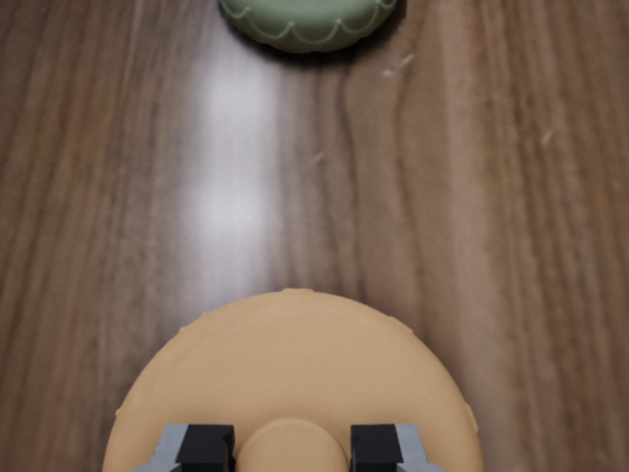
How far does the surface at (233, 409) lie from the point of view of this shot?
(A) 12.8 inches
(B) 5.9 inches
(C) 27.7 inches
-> B
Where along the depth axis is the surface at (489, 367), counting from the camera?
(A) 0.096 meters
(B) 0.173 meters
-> B
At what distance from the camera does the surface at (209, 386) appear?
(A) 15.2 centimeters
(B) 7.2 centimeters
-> A
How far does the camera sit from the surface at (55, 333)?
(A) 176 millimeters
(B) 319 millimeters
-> A
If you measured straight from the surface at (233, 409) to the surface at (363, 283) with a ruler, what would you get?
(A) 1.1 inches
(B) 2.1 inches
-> B
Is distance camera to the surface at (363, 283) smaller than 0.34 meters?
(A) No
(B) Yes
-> B
